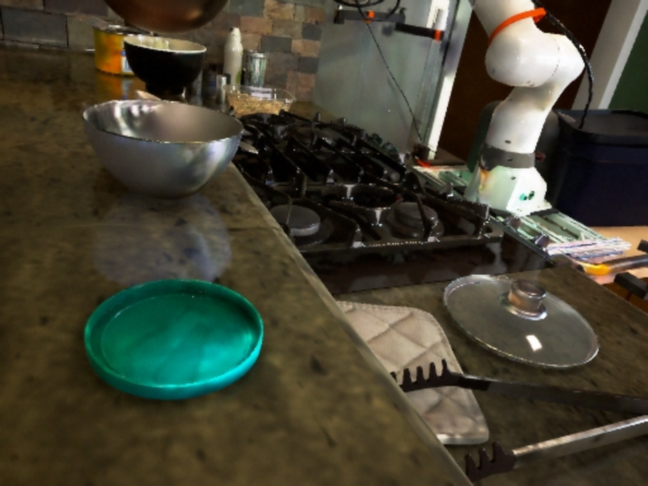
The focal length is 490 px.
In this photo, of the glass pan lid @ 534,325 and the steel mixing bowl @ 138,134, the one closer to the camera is the steel mixing bowl.
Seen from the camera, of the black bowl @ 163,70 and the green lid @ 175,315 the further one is the black bowl.
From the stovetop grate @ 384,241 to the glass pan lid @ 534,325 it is 232 mm.
